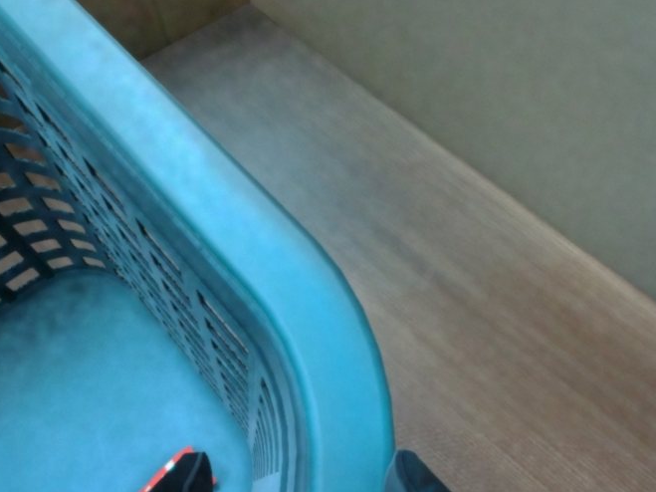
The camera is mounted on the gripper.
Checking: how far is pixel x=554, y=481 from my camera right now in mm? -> ~364 millimeters
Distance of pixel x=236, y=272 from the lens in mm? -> ~120 millimeters
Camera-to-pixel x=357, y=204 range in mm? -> ~455 millimeters
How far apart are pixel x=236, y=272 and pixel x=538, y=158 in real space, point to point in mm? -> ~358 millimeters
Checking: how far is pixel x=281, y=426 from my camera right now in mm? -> ~129 millimeters
